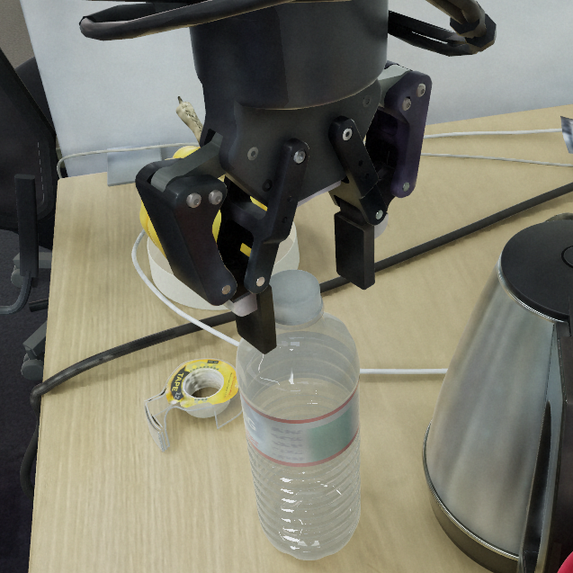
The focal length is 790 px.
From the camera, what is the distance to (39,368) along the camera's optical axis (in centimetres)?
173.7

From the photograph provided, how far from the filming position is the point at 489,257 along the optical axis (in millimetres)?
693

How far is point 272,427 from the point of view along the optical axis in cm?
40.3

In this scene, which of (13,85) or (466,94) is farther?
(13,85)

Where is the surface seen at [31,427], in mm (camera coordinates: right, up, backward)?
(-526, -292, -1663)

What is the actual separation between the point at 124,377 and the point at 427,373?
22.9cm

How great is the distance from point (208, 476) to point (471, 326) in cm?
21.7

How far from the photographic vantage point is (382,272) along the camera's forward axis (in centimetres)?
68.8

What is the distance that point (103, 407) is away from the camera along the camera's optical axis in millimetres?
590

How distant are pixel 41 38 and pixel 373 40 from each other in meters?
0.596

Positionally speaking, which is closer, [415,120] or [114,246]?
[415,120]

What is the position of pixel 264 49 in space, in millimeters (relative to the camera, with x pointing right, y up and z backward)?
(-7, 80, -267)

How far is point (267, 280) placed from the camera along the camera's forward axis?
0.335 m

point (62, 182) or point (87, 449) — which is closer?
point (87, 449)

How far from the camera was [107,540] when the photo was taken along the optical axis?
0.505 m

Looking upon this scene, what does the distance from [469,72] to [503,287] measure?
561 millimetres

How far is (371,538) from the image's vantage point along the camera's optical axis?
1.615 ft
